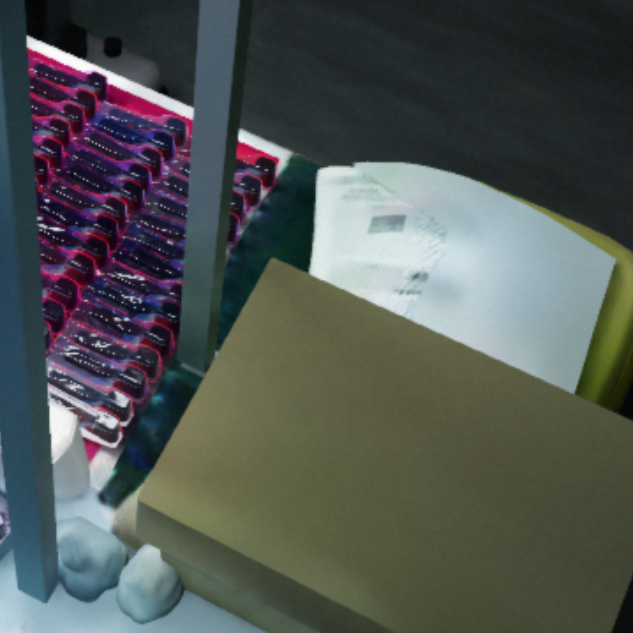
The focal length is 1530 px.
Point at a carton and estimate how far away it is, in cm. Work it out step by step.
Pixel: (395, 566)
Endpoints: (183, 413), (618, 611)
Apparent span = sqrt((618 - 183)^2 + (611 - 413)^2) = 478 px
Actual span ≈ 50.5 cm
Depth = focal length * actual span / apparent span = 1530 * 50.5 / 478 = 161.6 cm
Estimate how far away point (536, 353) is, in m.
2.070
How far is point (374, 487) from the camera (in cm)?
166.8
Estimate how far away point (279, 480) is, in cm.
167.1
